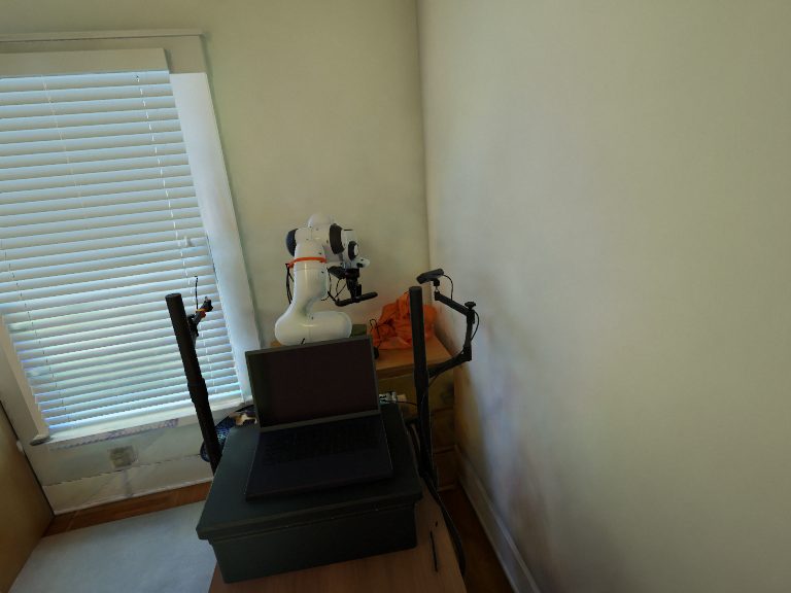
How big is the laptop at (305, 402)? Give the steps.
Actual span ≈ 38.1 cm
Opposite edges: (297, 343), (319, 489)
Span in the image = √((319 − 297)² + (489 − 343)²) = 148 px
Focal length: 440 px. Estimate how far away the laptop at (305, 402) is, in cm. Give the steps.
Depth = focal length × actual span ÷ span in the image = 440 × 38.1 ÷ 148 = 113.3 cm
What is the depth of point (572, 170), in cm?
100.7
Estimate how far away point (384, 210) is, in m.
2.203
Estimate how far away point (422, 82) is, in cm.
200.8
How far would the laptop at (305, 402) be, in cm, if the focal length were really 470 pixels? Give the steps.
Depth = focal length × actual span ÷ span in the image = 470 × 38.1 ÷ 148 = 121.0 cm
